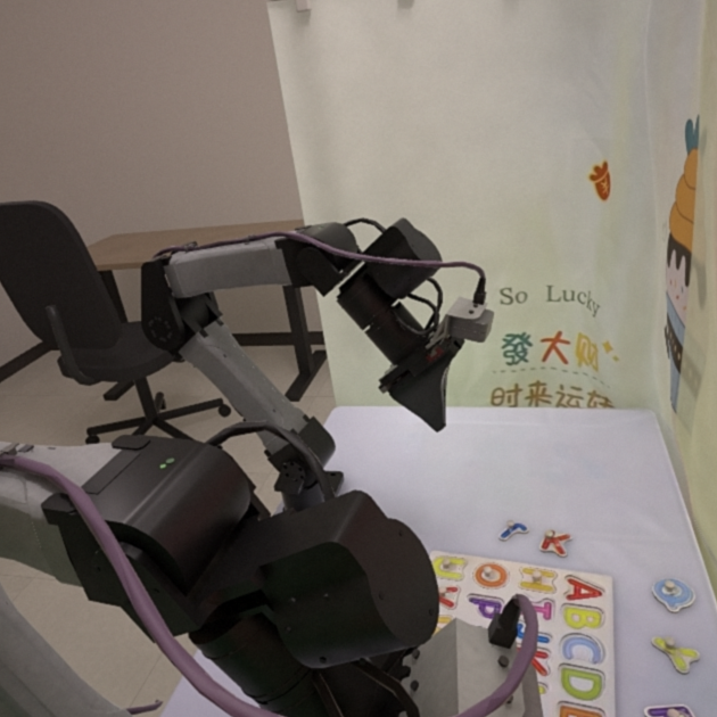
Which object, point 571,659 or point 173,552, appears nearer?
point 173,552

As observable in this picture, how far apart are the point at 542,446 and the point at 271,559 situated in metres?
0.819

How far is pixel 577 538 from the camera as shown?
81.6 centimetres

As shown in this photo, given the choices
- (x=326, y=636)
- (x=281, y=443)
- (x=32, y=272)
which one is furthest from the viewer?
(x=32, y=272)

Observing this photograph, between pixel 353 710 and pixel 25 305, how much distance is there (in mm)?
2285

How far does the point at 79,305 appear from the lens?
211.1 cm

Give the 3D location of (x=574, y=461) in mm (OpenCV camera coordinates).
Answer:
(345, 165, 968)

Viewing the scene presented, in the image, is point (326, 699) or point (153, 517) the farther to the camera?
point (326, 699)

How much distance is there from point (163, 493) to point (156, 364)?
211.6 centimetres

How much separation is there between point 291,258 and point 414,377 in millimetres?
198

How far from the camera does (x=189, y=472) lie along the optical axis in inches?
11.94

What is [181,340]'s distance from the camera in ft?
2.645

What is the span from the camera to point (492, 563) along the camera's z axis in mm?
787

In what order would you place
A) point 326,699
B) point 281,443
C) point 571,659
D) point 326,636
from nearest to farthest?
point 326,636, point 326,699, point 571,659, point 281,443

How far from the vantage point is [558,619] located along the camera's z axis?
0.698m

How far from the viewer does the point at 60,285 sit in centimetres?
208.2

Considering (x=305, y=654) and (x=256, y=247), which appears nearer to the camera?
(x=305, y=654)

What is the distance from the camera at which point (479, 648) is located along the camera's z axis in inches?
12.68

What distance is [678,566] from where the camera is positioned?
0.752 m

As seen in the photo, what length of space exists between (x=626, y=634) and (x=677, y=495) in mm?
271

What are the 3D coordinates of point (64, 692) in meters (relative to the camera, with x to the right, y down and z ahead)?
(-0.215, 0.244, 0.442)

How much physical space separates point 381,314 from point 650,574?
1.519ft

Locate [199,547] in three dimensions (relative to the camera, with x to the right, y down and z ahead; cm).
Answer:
(-7.5, 8.9, 28.5)
